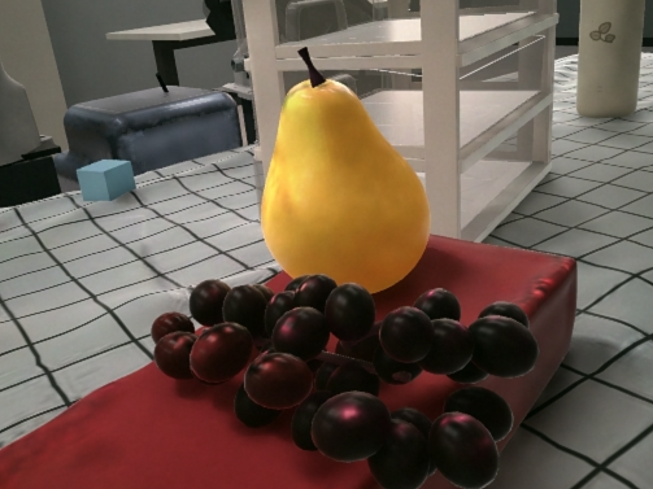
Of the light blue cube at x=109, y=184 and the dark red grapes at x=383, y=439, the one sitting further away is the light blue cube.
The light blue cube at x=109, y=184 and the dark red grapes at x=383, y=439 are 49 cm apart.
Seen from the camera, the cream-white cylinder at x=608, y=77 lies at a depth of 71 cm.
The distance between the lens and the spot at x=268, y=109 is 45 cm.
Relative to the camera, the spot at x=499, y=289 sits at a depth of 28 cm.
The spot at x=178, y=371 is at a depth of 23 cm.
